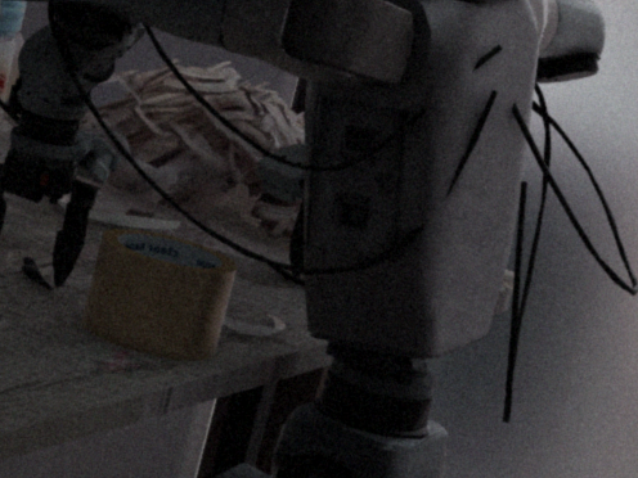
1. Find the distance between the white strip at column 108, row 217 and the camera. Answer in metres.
3.44 meters
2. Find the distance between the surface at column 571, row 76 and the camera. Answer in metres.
3.29 meters
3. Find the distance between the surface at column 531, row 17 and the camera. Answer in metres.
3.03 meters
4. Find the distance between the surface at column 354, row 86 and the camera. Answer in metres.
2.92 meters
